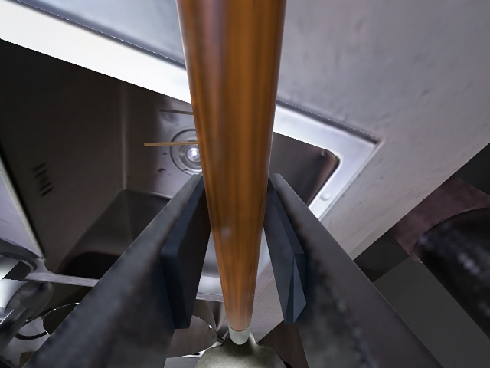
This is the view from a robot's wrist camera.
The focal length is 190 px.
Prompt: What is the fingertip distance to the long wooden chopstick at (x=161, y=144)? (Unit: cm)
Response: 35.1 centimetres

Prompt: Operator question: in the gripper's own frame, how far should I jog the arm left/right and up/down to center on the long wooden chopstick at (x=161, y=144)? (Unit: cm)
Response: left 15.3 centimetres, down 3.0 centimetres

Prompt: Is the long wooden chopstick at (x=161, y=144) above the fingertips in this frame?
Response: yes

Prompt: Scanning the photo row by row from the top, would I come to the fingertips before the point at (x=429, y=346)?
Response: yes

